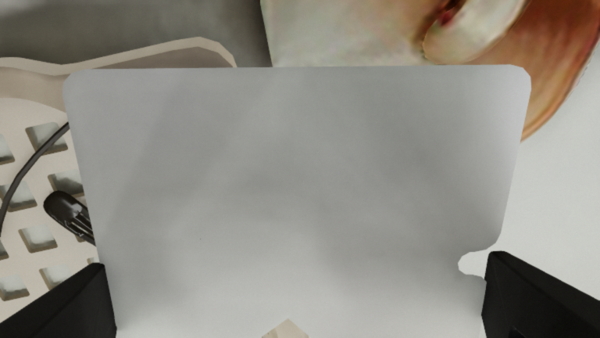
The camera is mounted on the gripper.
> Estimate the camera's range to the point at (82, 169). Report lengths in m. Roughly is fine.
I'd say 0.11 metres.
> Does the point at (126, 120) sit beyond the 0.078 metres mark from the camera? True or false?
True.
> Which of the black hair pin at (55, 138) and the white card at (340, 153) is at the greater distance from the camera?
The black hair pin.
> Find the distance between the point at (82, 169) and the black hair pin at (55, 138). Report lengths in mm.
64 millimetres or so.
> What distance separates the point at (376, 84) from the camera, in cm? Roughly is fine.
About 10 centimetres from the camera.
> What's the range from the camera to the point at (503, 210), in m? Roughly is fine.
Its depth is about 0.11 metres.
